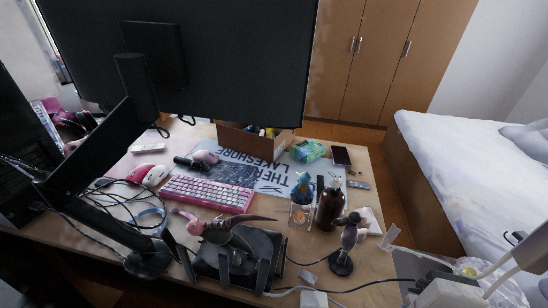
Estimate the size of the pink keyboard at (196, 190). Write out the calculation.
Actual size ≈ 31.6 cm
Edge pixels: (164, 184), (249, 202)
Apparent size = √((249 - 164)² + (202 - 184)²) = 87 px
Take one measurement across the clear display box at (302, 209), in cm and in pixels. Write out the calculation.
Actual size ≈ 6.9 cm
Edge pixels: (290, 208), (314, 211)
Apparent size = √((314 - 290)² + (211 - 208)²) = 24 px
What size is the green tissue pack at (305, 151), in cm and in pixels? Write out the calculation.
Actual size ≈ 15.3 cm
Edge pixels: (293, 157), (322, 144)
Apparent size = √((322 - 293)² + (157 - 144)²) = 32 px
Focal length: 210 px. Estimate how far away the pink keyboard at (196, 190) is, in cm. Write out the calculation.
Distance = focal length × actual size / apparent size = 210 × 31.6 / 87 = 76.3 cm
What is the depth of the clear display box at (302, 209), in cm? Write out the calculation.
Distance = focal length × actual size / apparent size = 210 × 6.9 / 24 = 60.4 cm
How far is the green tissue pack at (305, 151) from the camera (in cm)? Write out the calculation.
Distance = focal length × actual size / apparent size = 210 × 15.3 / 32 = 100.4 cm
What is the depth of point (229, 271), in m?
0.520
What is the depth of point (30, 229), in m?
0.630
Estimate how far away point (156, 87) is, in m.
0.483
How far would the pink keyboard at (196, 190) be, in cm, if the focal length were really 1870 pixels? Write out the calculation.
Distance = focal length × actual size / apparent size = 1870 × 31.6 / 87 = 679.2 cm
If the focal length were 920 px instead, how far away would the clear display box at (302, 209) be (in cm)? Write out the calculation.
Distance = focal length × actual size / apparent size = 920 × 6.9 / 24 = 264.5 cm
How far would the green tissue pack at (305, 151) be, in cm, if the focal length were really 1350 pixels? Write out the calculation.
Distance = focal length × actual size / apparent size = 1350 × 15.3 / 32 = 645.5 cm
